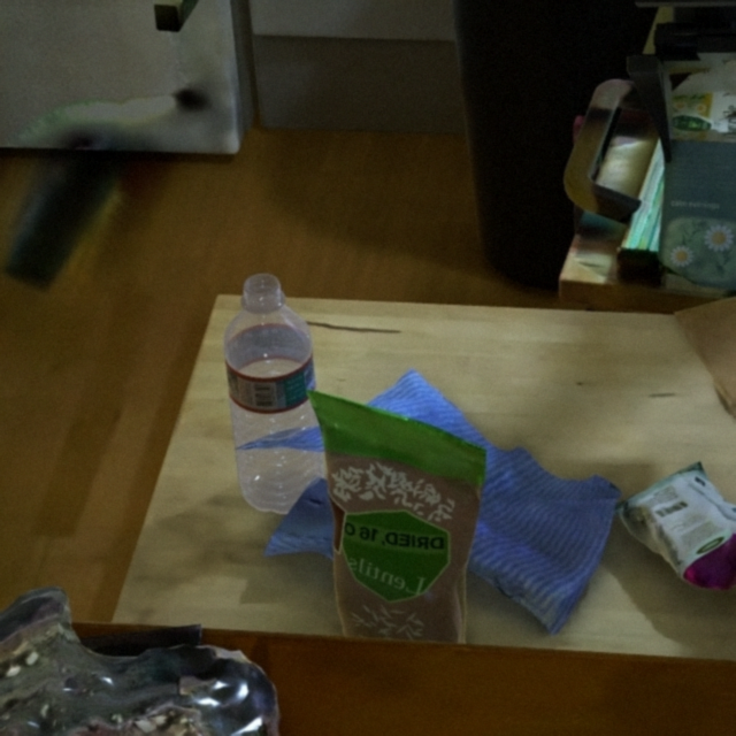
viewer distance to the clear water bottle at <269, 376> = 1.82 m
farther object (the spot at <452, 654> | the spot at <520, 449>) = the spot at <520, 449>
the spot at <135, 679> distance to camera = 1.49 m
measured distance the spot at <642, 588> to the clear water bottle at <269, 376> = 0.31 m
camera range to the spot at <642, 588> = 1.82 m
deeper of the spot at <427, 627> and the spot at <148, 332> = the spot at <148, 332>
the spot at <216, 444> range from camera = 1.98 m
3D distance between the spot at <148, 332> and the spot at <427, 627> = 1.86 m
